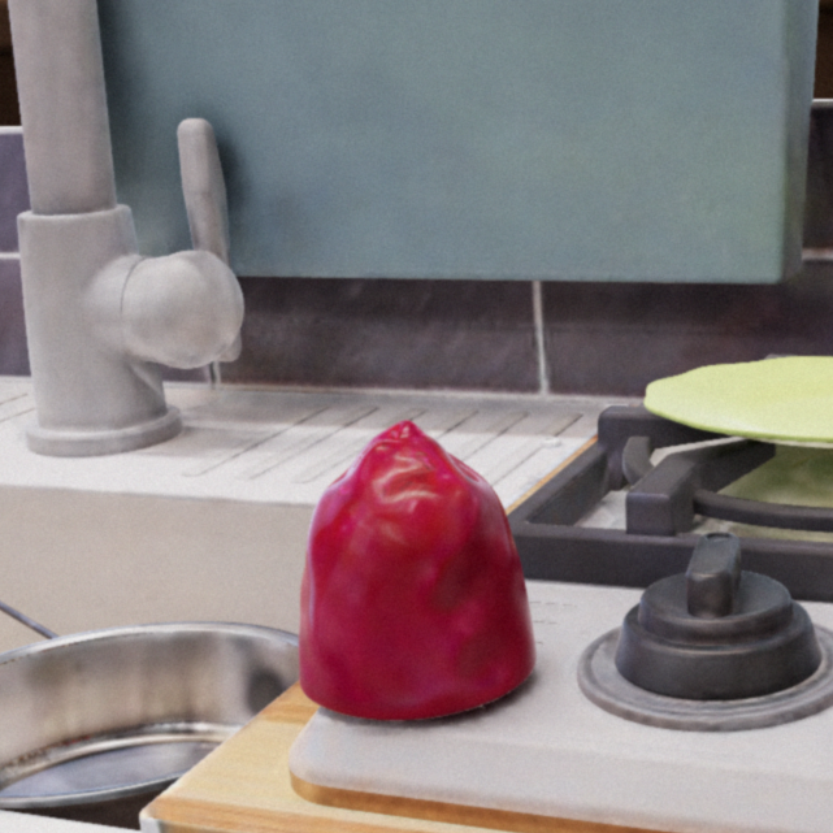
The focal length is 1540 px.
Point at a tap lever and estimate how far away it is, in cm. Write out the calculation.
Pixel: (195, 303)
Endpoints: (179, 367), (195, 118)
Size in the image = √((195 - 179)² + (367 - 118)²) = 250 px
True size ≈ 7.7 cm
Depth = focal length × true size / size in the image = 1540 × 7.7 / 250 = 47.4 cm
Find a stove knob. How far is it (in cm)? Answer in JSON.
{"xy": [702, 610], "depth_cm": 25.8}
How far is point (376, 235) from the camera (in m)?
0.488
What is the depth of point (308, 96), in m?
0.475
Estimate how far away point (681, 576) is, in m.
0.278
